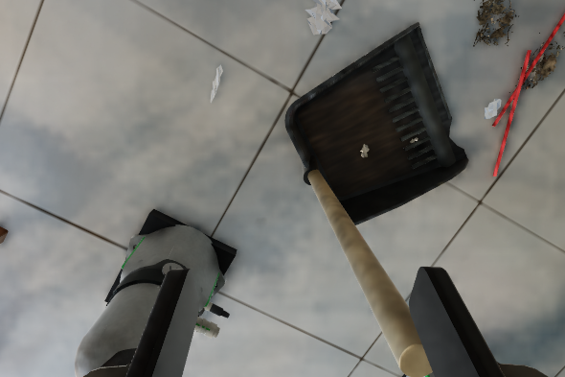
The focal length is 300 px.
From the wrist camera view, how far is the spot at <201, 71> from the fingertips? -> roughly 448 mm
Which way must you shift to be aligned with the spot at <310, 153>: left or right? -> right
How far are the gripper fingertips from the spot at <278, 187>? -> roughly 438 mm
From the tips of the fingers, how far forward along the approach axis is the spot at <310, 153>? -> roughly 382 mm
